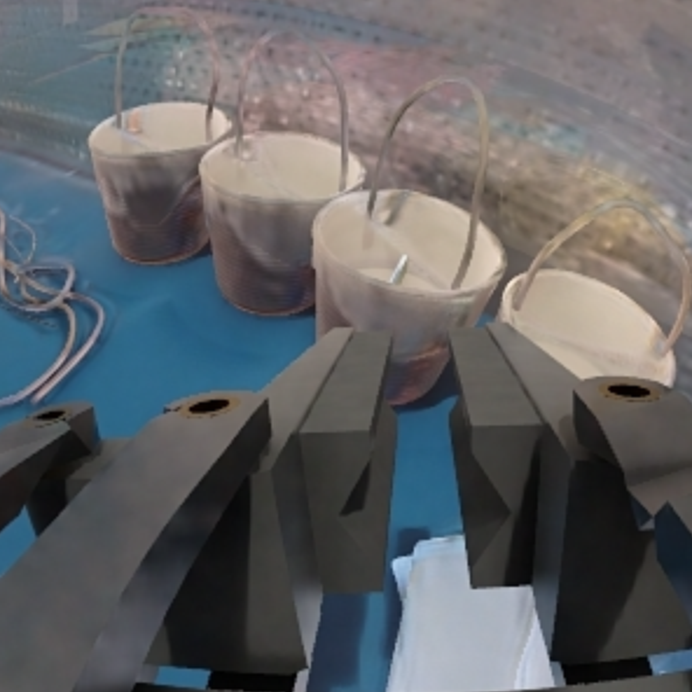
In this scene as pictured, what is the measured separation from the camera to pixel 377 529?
0.226 feet

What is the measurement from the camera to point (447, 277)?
246mm

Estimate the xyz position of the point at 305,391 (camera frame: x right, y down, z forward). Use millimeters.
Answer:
(-5, 6, 71)

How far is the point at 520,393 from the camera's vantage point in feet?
0.216

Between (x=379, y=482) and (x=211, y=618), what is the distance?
3.6 centimetres

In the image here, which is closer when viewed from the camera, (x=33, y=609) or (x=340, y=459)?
(x=33, y=609)

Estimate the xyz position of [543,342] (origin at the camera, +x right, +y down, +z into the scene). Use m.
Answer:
(0.084, -0.003, 0.229)

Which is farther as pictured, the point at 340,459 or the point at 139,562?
the point at 340,459

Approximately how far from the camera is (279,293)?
0.258 m

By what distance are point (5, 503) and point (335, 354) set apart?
0.191 feet

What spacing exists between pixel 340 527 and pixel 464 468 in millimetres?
30

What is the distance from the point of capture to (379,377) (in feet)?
0.255

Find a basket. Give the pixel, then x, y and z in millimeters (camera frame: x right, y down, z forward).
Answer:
[436,284], at (40, -29, 252)

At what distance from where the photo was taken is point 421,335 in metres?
0.199

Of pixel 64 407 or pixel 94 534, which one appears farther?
pixel 64 407

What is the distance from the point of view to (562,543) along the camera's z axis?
0.046m

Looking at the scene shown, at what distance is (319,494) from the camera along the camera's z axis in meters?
0.060
